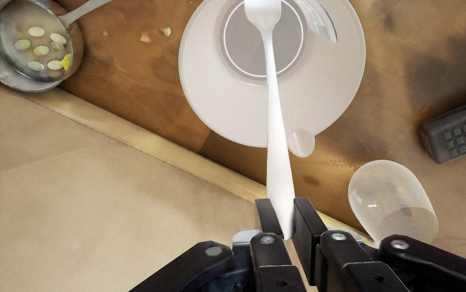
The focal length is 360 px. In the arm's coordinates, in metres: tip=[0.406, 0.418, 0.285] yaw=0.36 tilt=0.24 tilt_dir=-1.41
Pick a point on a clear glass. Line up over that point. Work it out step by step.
Clear glass: pixel (375, 195)
Where the gripper would land: (257, 73)
Gap right in the picture ≈ 0.122 m
Gap up in the picture ≈ -0.108 m
Picture right, in the arm's axes = (cos(yaw), sin(yaw)) = (cos(0.36), sin(0.36)) = (0.936, 0.352)
Picture up, in the arm's axes = (-sin(yaw), cos(yaw)) = (-0.352, 0.936)
Move = gap right × picture right + gap up × picture up = 0.122 × (0.936, 0.352) + (-0.108) × (-0.352, 0.936) = (0.152, -0.058) m
Target = tip + move = (0.406, 0.418) + (0.152, -0.058) = (0.558, 0.360) m
Distance to move = √(0.152² + (-0.058)²) = 0.163 m
Lined up already (within 0.02 m)? 0.163 ≥ 0.02, so no
